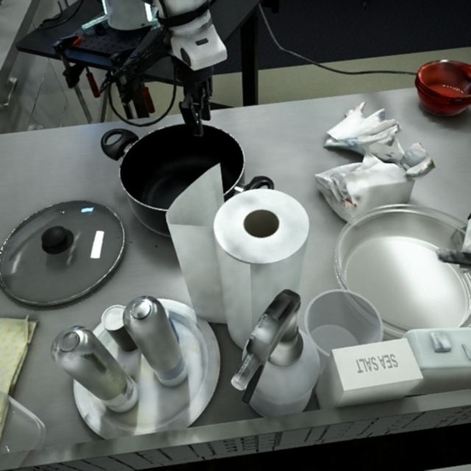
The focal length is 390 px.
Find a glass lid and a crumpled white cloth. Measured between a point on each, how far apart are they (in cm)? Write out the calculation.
Glass lid: at (62, 269), depth ~ 72.6 cm
Crumpled white cloth: at (392, 187), depth ~ 76.9 cm
Offset across the image ~ 64.6 cm
Depth offset = 76.9 - 72.6 = 4.3 cm
Distance = sqrt(offset across the image**2 + depth offset**2) = sqrt(64.6**2 + 4.3**2) = 64.7 cm
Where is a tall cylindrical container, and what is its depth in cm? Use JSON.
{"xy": [118, 394], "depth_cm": 53.9}
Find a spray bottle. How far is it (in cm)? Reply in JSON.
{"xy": [272, 358], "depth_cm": 45.3}
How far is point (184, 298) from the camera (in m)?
0.708
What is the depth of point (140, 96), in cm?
126.5
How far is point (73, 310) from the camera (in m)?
0.705
